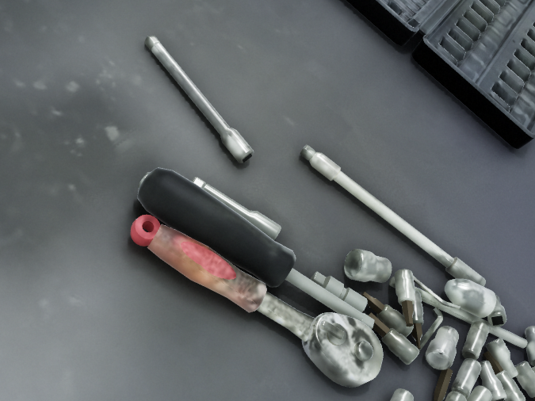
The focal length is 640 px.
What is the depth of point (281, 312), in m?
0.327
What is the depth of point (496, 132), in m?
0.507
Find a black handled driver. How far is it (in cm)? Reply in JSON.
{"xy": [179, 204], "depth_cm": 31.7}
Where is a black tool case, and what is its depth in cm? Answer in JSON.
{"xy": [471, 21], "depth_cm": 56.3}
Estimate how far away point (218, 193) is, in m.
0.351
